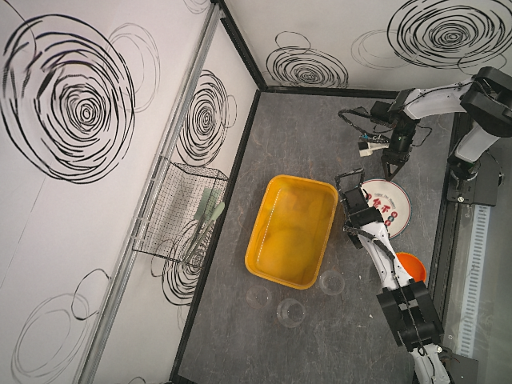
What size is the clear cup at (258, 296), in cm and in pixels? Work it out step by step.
Actual size ≈ 8.4 cm
Edges: (245, 296), (271, 296)
Size in the image = 271 - 245 = 26 px
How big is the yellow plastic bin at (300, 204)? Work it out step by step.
Actual size ≈ 35.7 cm
Edges: (276, 282), (307, 178)
Size in the image = √((307 - 276)² + (282 - 178)²) = 109 px
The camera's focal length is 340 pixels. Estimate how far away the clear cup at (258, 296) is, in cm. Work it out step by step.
Distance = focal length × actual size / size in the image = 340 × 8.4 / 26 = 109.8 cm
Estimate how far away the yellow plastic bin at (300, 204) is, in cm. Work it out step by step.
Distance = focal length × actual size / size in the image = 340 × 35.7 / 109 = 111.4 cm
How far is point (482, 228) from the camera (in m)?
1.004
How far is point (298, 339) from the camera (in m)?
1.084
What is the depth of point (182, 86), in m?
0.996
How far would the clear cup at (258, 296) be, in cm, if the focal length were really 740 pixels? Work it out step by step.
Distance = focal length × actual size / size in the image = 740 × 8.4 / 26 = 239.1 cm
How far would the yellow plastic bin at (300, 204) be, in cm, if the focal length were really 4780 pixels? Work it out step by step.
Distance = focal length × actual size / size in the image = 4780 × 35.7 / 109 = 1565.6 cm
